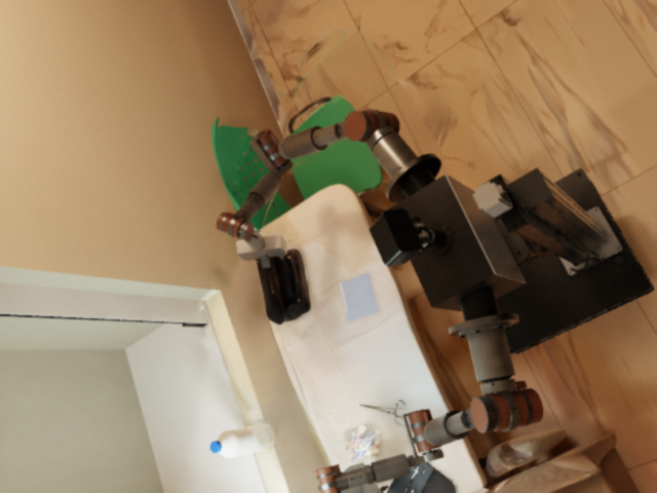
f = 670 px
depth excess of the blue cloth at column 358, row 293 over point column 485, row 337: 0.65m
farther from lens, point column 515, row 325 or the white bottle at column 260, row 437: point column 515, row 325
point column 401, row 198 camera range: 1.87m
